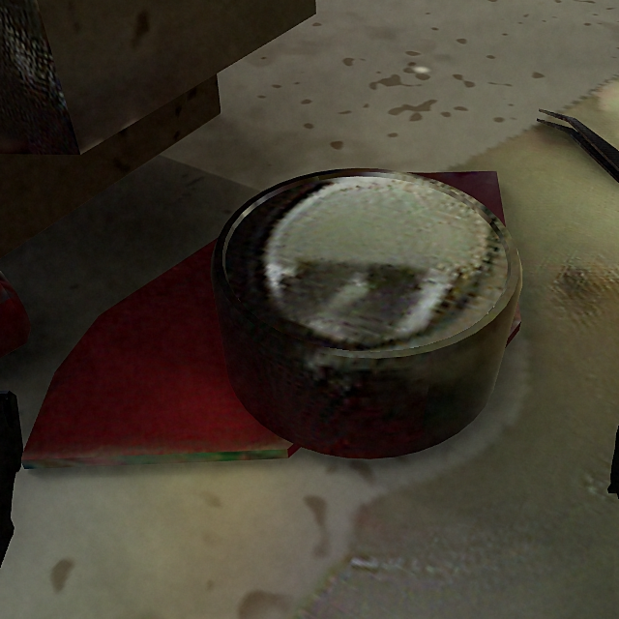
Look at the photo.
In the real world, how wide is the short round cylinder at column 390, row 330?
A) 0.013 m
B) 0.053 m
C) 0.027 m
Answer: B) 0.053 m
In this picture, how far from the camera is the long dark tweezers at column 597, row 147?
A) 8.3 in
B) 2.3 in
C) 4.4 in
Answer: A) 8.3 in
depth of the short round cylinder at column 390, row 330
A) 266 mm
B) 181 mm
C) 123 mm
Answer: C) 123 mm
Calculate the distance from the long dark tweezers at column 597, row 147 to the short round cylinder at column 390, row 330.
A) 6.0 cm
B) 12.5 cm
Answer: B) 12.5 cm
